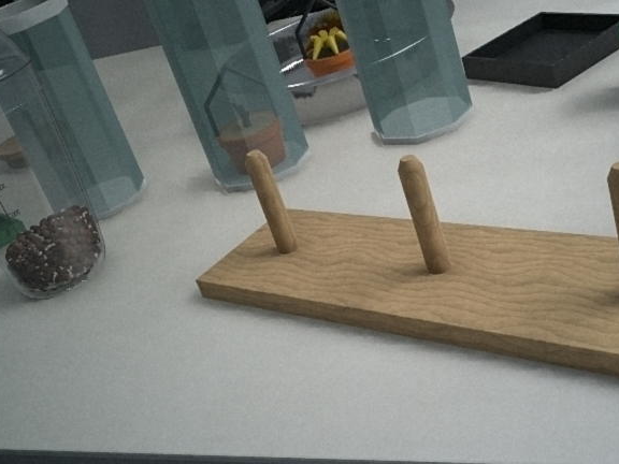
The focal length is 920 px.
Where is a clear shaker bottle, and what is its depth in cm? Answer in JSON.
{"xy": [9, 200], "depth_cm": 62.5}
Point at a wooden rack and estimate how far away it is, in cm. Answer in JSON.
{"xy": [480, 293], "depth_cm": 48.0}
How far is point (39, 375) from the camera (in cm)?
57.8
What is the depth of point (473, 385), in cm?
44.0
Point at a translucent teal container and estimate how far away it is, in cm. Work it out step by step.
Position in the image: (433, 81)
Endpoints: (358, 77), (458, 51)
Size in the image = sqrt((458 - 358)^2 + (77 - 51)^2) = 103 px
Real size: about 8.0 cm
Depth = focal length * real size / size in the image = 920 * 8.0 / 103 = 71.5 cm
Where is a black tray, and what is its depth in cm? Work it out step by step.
Position in the image: (551, 45)
Endpoints: (478, 48), (614, 52)
Size in the image = sqrt((614 - 478)^2 + (52 - 48)^2) = 136 px
Real size: about 11.7 cm
Depth = focal length * real size / size in the image = 920 * 11.7 / 136 = 79.1 cm
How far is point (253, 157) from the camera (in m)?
0.558
